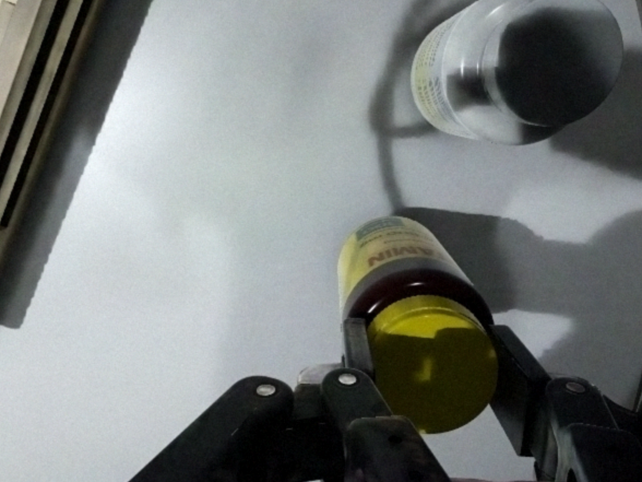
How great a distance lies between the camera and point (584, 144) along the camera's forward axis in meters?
0.276

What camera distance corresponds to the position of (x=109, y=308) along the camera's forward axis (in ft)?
0.964

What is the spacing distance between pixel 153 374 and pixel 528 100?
0.243 meters

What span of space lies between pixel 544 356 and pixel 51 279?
10.98 inches

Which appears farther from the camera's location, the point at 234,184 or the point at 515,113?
the point at 234,184

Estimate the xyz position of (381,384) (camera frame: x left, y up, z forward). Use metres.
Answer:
(-0.018, -0.042, 0.155)

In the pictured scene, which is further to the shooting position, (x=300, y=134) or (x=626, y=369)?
(x=626, y=369)

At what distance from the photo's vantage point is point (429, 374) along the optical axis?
0.154 meters

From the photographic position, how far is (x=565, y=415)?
0.112 m

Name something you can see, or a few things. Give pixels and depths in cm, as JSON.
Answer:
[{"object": "white cylinder", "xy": [559, 66], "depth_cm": 16.6}]

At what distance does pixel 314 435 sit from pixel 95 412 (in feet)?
0.786

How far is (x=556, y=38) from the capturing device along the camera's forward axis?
0.164 metres

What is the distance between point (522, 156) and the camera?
0.908 ft

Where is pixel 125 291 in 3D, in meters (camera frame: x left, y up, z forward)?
(0.108, -0.028, 0.291)

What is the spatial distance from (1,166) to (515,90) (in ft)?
0.718

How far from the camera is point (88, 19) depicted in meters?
0.246

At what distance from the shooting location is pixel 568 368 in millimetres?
307

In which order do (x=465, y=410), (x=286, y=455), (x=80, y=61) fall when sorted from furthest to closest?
(x=80, y=61), (x=465, y=410), (x=286, y=455)
